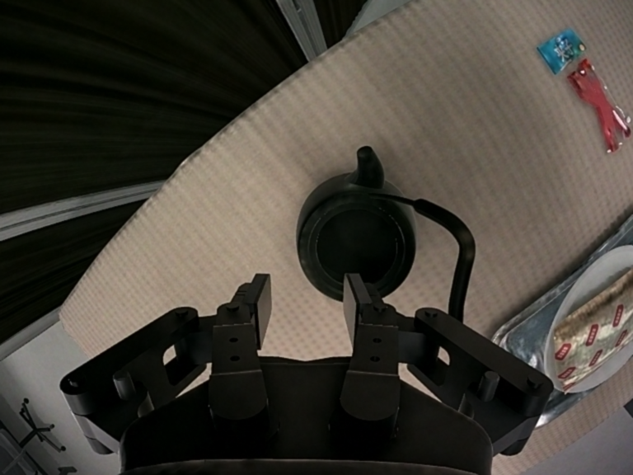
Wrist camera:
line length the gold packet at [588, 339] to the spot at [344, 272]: 26.5 cm
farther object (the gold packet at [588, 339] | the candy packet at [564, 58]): The gold packet
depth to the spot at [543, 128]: 21.9 cm
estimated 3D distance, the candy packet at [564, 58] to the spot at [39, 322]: 121.3 cm
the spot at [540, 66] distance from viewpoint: 20.5 cm
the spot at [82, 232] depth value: 60.5 cm
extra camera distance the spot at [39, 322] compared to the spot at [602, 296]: 43.1 cm
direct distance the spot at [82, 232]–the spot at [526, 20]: 86.8 cm
